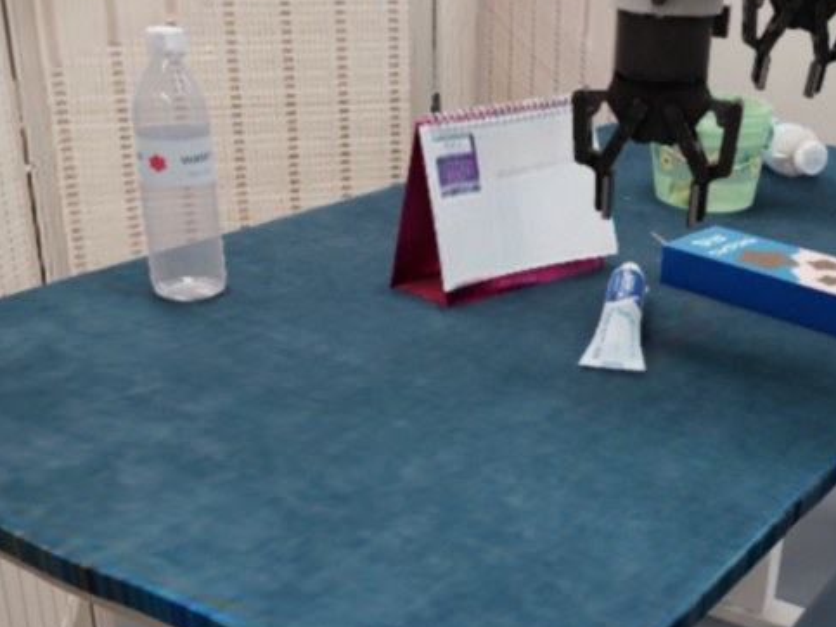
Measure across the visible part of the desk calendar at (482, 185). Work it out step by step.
True size ≈ 17.0 cm
Edges: (462, 109), (511, 290)
Size in the image = √((511 - 462)² + (290 - 109)²) = 188 px
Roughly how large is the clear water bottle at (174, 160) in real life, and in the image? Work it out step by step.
True size ≈ 19.9 cm
Edges: (164, 59), (190, 301)
Size in the image = √((190 - 164)² + (301 - 59)²) = 243 px
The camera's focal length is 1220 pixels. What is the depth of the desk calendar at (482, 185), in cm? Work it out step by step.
Depth = focal length · true size / size in the image = 1220 · 17.0 / 188 = 110.3 cm
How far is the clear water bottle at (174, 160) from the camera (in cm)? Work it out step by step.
Depth = focal length · true size / size in the image = 1220 · 19.9 / 243 = 99.9 cm
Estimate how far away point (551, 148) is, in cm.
113.9
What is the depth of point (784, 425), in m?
0.903
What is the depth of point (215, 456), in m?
0.808
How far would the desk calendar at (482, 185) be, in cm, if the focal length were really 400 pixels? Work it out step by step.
Depth = focal length · true size / size in the image = 400 · 17.0 / 188 = 36.2 cm
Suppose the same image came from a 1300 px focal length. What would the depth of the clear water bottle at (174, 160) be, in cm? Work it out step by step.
Depth = focal length · true size / size in the image = 1300 · 19.9 / 243 = 106.5 cm
